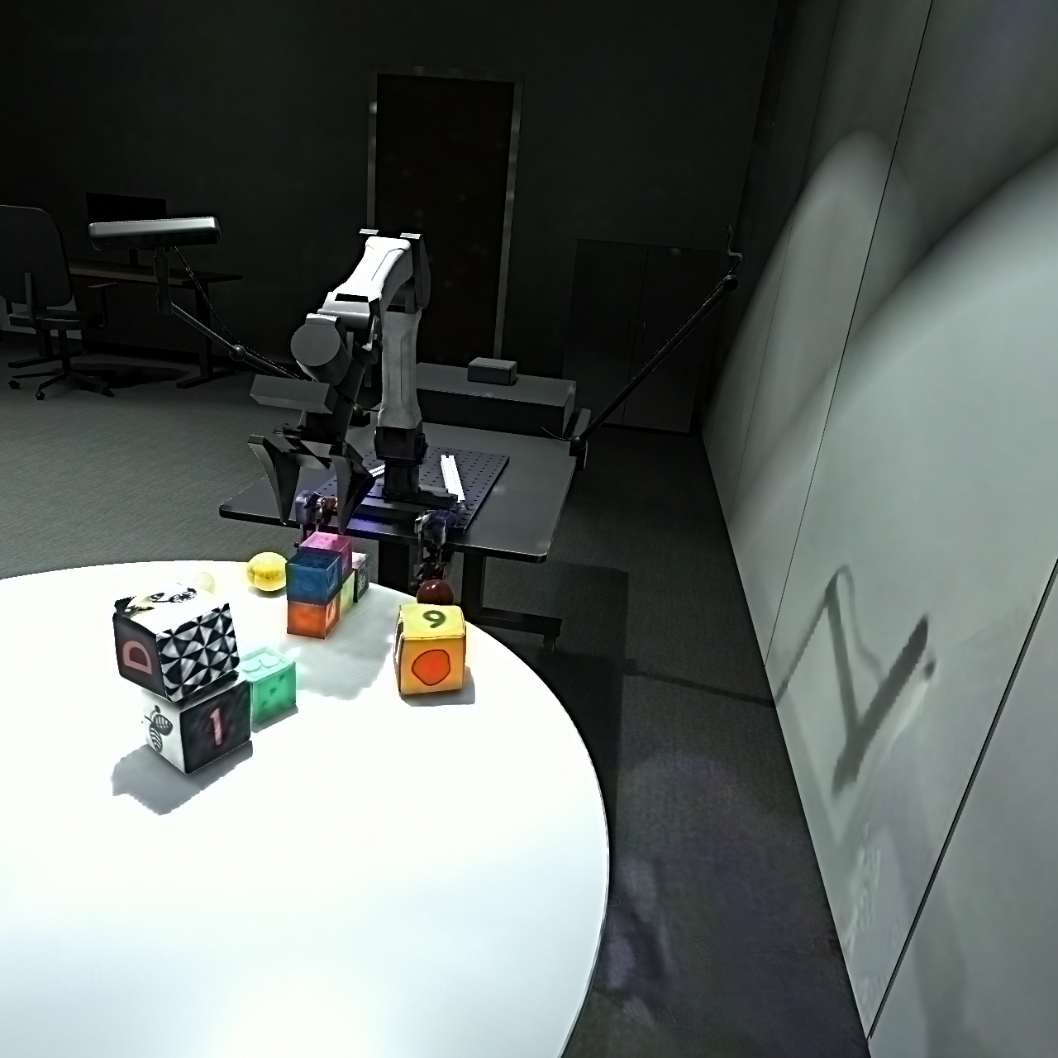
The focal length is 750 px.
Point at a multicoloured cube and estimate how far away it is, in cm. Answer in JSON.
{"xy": [440, 647], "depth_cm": 87.2}
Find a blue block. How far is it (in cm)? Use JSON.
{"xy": [317, 566], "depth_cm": 95.3}
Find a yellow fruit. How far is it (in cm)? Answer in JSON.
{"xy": [264, 576], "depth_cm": 106.6}
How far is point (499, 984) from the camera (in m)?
0.566
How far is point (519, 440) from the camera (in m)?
1.905
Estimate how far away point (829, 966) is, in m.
1.428
